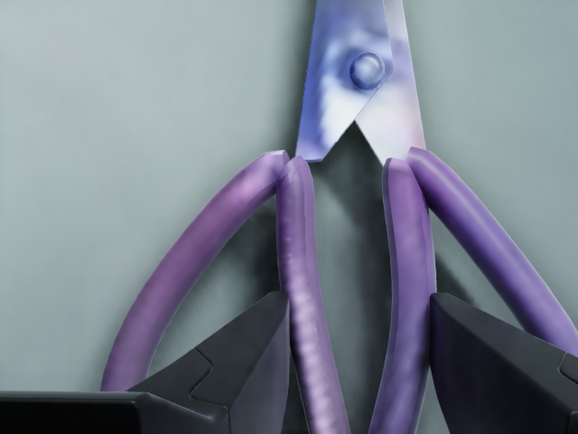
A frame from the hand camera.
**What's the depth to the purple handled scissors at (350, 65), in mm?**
Around 112 millimeters.

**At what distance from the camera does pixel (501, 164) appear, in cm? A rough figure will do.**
13 centimeters.

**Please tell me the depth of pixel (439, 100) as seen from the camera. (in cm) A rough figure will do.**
13 centimeters or so.

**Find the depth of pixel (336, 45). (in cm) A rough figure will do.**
Pixel (336, 45) sits about 11 centimeters away.

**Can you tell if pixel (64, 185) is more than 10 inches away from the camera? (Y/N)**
N.

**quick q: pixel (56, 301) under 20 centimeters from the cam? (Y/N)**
Y.

